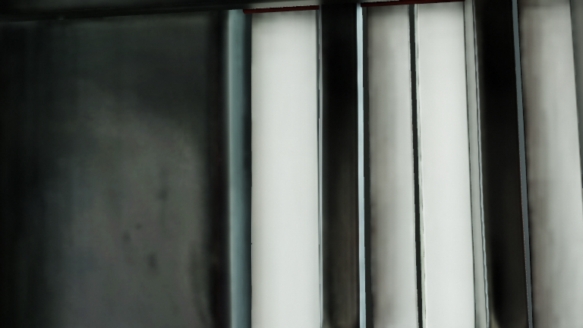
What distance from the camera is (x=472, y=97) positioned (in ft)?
0.598

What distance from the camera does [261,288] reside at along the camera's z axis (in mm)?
189

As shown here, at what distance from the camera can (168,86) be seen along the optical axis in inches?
7.39

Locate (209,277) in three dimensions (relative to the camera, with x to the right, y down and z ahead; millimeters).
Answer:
(-22, 30, 180)

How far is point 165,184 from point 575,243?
0.110 m

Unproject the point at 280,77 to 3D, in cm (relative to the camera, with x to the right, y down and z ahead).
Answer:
(-0.3, -2.5, 19.6)

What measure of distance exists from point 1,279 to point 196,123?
0.226ft

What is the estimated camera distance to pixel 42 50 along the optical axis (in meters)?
0.194

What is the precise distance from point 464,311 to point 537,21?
8.2cm

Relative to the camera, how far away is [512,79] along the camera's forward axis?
176 millimetres

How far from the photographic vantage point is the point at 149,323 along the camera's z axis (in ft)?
0.591

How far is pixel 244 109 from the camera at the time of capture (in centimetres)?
21.0

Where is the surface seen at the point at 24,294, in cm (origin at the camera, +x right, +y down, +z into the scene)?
(-7.3, 3.6, 18.6)

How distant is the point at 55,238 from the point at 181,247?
1.43 inches

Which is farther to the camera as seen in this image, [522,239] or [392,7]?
[392,7]

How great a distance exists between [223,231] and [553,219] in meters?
0.088

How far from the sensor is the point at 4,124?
0.193 metres

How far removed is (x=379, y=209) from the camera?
0.187 meters

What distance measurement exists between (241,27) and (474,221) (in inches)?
3.57
